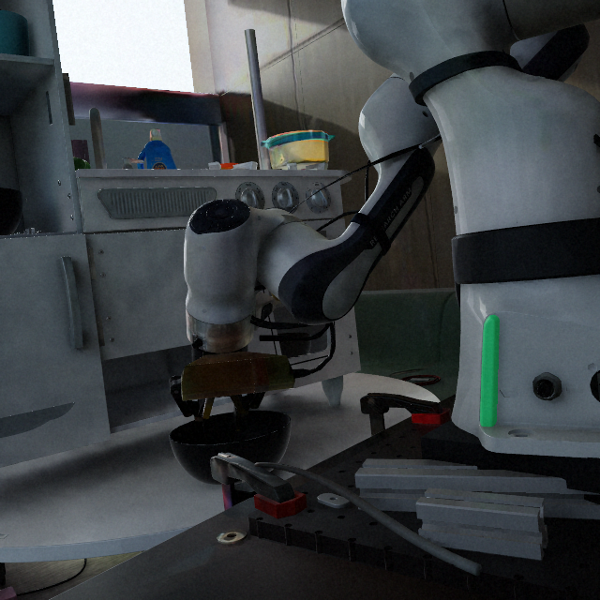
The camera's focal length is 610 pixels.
Input: What depth does the camera see the yellow pot located at (x=304, y=155) at? (in inches) Tell me briefly.
Output: Roughly 46.8 inches from the viewpoint.
Input: How much larger is the depth of the surface at (x=168, y=303) than that of the surface at (x=229, y=381)? (in inches) Tell me briefly.
Output: By about 8.5 inches.
Input: Which is nearer in depth, the surface at (x=550, y=431) or the surface at (x=421, y=120)? Tell me briefly.
Output: The surface at (x=550, y=431), by the look of it.
Input: How far off is the surface at (x=354, y=562) from whoever took this picture? (in inches) Tell me briefly.
Output: 14.7 inches.
Input: At what distance from the camera does the surface at (x=164, y=172) appear? (in inches) Answer in a sentence.
Output: The depth is 37.1 inches.
Input: Less than 100 inches between the lens and the surface at (x=292, y=363)? (yes/no)
Output: yes
Input: Determine the distance from the surface at (x=168, y=303) to the yellow pot located at (x=304, y=155). (in inches) Answer in a sentence.
Output: The distance is about 16.9 inches.
